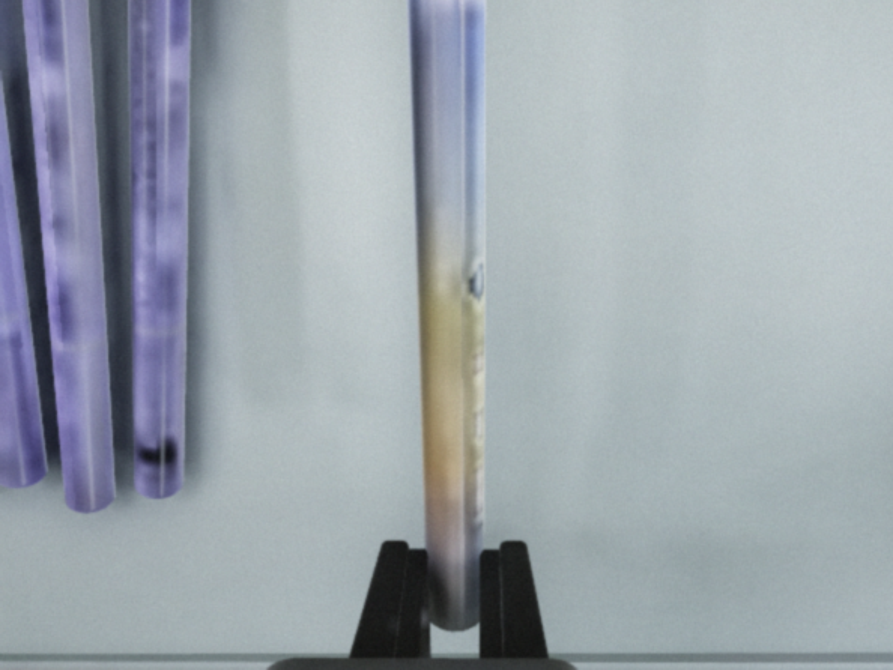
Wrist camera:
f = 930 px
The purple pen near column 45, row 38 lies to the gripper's left.
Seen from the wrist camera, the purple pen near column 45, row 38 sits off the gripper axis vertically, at 8.4cm up.
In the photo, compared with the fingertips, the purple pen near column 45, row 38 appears higher.
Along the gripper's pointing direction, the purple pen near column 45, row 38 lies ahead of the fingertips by 3.1cm.
